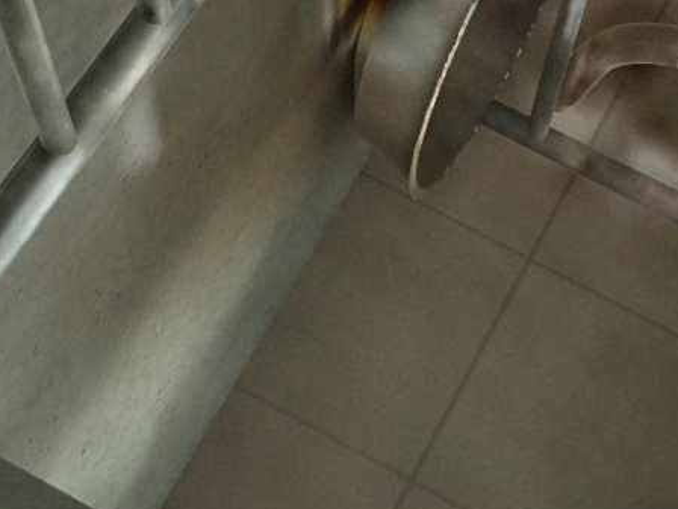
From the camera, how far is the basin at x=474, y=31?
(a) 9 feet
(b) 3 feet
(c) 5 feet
c
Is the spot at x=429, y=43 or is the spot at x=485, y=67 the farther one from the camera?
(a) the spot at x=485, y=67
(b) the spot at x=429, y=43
a
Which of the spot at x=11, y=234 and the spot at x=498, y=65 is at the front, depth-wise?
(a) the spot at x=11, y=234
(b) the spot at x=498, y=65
a
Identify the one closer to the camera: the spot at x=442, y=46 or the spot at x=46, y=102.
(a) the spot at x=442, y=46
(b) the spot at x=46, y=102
b
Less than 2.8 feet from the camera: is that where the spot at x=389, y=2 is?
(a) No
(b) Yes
a
